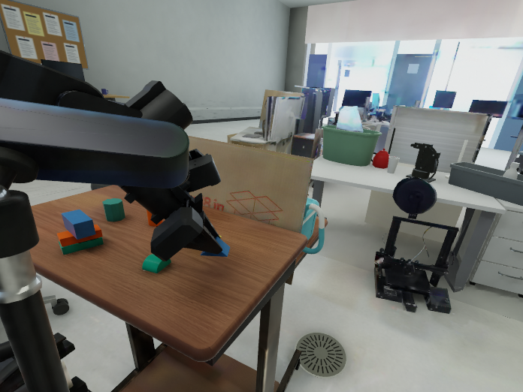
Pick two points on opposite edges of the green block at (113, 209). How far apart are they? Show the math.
Physical span ≈ 5.3 cm
Edges: (111, 198), (116, 221)
Apparent span = √((116 - 111)² + (221 - 198)²) = 24 px
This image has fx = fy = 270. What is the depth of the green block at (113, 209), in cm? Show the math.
Depth = focal length × physical span / apparent span = 270 × 5.3 / 24 = 59.6 cm
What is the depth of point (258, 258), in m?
0.504
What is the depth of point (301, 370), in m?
1.124
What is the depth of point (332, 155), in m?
2.118
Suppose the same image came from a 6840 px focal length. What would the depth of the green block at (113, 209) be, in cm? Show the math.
Depth = focal length × physical span / apparent span = 6840 × 5.3 / 24 = 1510.5 cm
